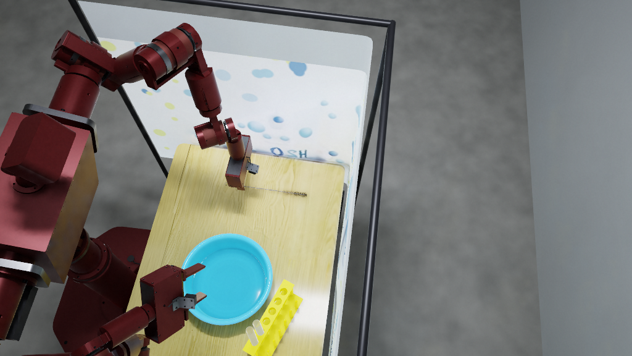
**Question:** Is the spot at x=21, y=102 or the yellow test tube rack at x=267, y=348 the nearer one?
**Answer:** The yellow test tube rack at x=267, y=348

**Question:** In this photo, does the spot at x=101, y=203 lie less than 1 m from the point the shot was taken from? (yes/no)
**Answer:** No

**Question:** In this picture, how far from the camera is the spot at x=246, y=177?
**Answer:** 1.69 m

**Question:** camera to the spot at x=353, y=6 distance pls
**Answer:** 3.06 m

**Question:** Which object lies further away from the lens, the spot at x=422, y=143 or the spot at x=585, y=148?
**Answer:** The spot at x=422, y=143

